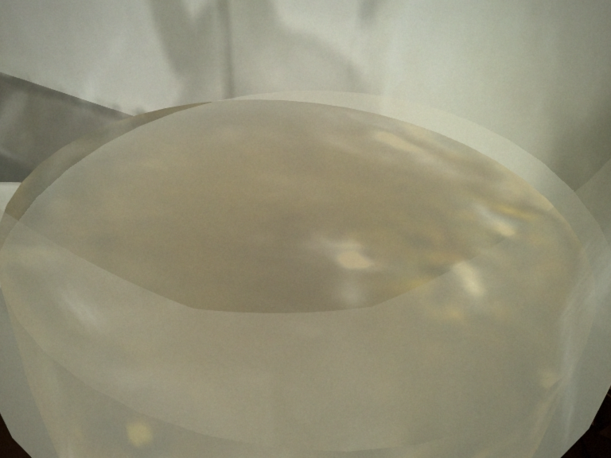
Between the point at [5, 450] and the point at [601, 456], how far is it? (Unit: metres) 0.061 metres
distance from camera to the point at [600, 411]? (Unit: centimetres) 4.7 centimetres
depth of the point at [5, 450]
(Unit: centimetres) 5.3 centimetres
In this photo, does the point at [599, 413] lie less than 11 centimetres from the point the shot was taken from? Yep
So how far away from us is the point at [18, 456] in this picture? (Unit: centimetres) 5.6 centimetres
